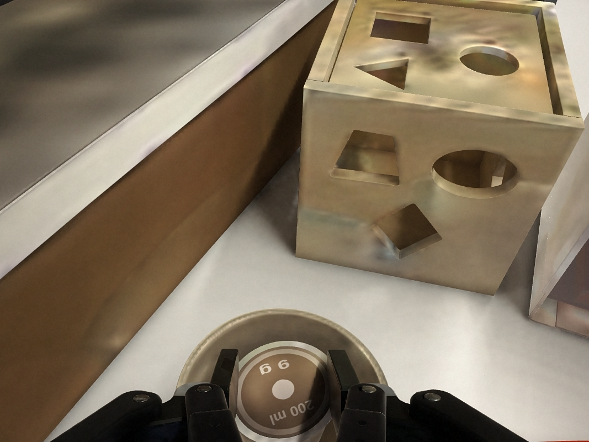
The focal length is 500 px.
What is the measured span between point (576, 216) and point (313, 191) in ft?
0.507

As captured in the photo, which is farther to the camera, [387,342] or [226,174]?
[226,174]

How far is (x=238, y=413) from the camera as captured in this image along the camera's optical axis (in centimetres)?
19.4

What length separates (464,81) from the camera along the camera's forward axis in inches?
11.26

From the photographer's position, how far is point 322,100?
10.69 inches

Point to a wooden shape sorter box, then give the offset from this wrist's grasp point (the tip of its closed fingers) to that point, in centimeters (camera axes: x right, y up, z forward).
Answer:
(418,206), offset (8.0, 7.1, 10.4)

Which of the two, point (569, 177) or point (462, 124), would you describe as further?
point (569, 177)

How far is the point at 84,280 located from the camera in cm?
25.4

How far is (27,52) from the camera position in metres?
0.299

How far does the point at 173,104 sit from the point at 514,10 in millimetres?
240

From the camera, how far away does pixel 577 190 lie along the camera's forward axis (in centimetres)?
31.8

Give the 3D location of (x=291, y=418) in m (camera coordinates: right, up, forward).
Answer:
(-0.001, -0.076, 0.193)

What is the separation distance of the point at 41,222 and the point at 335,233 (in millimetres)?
190

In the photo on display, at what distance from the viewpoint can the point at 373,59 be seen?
0.299m

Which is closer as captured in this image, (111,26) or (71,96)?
(71,96)

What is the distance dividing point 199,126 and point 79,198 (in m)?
0.093

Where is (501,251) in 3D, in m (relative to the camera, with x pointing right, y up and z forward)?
(0.129, -0.019, 0.321)

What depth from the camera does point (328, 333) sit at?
217 mm
